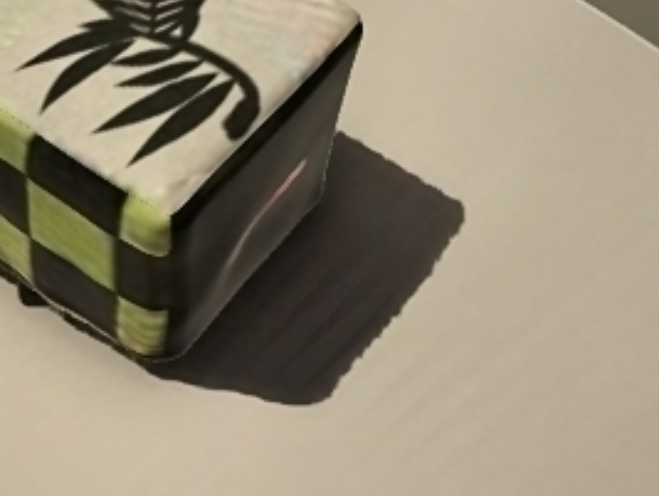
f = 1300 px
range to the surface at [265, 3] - 30.9 cm
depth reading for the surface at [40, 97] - 28.8 cm
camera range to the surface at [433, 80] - 40.9 cm
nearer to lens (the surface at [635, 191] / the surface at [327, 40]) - the surface at [327, 40]
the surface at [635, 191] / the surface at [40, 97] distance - 19.0 cm
